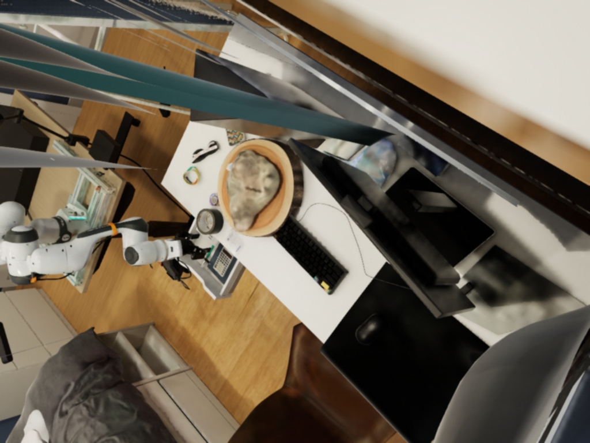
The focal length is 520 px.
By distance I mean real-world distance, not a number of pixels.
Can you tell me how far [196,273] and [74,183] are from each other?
2.624 feet

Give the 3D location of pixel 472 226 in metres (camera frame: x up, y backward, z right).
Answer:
(-0.015, -1.432, 0.486)

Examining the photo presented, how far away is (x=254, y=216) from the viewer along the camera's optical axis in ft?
5.84

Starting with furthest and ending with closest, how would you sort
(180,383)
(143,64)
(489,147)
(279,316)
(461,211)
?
(180,383)
(279,316)
(489,147)
(461,211)
(143,64)

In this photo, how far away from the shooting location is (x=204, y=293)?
3079 mm

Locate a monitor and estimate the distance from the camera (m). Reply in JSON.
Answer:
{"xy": [405, 235], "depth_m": 1.217}

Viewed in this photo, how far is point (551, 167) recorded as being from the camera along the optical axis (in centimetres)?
201.1

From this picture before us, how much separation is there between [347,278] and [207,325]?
5.274 feet

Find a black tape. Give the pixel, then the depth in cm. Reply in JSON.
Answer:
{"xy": [215, 212], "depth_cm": 195.8}

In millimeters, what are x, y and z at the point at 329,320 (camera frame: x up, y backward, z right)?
(-324, -1713, 114)

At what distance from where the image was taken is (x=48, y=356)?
3467 mm

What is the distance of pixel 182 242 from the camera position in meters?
2.07

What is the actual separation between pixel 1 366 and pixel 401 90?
113.04 inches

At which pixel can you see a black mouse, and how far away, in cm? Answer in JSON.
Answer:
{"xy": [378, 327], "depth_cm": 157.7}

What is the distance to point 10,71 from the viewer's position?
47.2 centimetres

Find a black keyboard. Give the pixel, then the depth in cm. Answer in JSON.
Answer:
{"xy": [289, 240], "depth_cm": 177.0}

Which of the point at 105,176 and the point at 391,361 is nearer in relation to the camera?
the point at 391,361

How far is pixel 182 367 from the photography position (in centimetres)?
312.5

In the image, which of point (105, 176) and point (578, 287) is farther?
point (105, 176)

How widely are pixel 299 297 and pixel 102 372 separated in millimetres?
1487

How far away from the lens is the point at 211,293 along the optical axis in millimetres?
2233
